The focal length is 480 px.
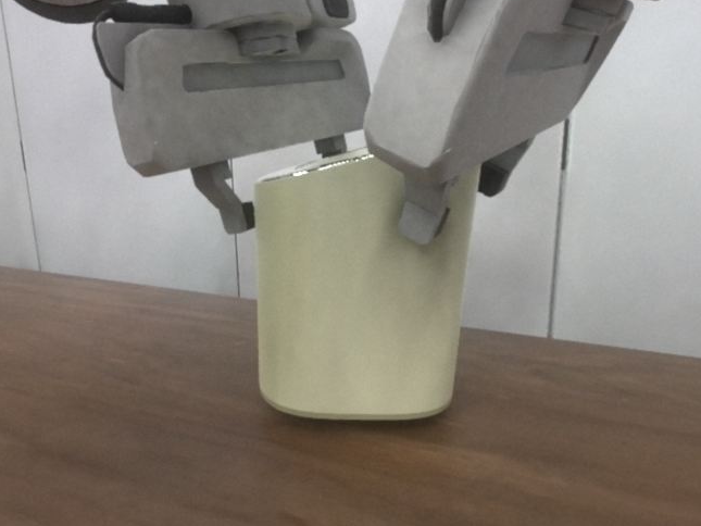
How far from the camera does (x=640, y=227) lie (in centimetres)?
43.4

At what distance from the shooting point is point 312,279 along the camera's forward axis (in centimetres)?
25.5

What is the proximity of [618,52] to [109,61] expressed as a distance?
15.89 inches

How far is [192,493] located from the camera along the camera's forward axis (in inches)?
9.12

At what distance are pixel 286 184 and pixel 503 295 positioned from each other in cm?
32.2

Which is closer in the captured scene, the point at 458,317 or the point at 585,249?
the point at 458,317

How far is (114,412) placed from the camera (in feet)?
0.996

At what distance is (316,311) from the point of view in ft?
0.846

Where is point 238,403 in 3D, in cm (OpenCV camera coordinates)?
(-7.3, 9.2, 31.4)

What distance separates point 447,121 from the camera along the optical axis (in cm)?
15.6

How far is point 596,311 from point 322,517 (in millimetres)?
356

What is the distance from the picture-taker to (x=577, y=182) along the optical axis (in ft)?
1.464

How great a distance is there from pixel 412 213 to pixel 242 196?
1.424 ft

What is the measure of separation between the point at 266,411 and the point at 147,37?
0.739 feet

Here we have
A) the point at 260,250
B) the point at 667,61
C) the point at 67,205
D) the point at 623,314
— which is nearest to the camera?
the point at 260,250

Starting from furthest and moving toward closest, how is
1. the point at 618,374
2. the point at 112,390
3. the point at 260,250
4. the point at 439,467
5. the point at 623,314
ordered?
the point at 623,314 > the point at 618,374 > the point at 112,390 > the point at 260,250 > the point at 439,467

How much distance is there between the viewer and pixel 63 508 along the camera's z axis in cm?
22.2

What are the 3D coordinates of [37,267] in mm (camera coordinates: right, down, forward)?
(-529, 8, 804)

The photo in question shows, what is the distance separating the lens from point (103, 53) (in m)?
0.240

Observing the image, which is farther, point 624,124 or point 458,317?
point 624,124

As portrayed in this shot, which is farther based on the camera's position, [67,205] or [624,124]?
[67,205]

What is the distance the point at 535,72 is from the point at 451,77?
0.068 metres

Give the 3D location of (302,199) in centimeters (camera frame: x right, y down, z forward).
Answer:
(-2.5, -3.3, 24.8)
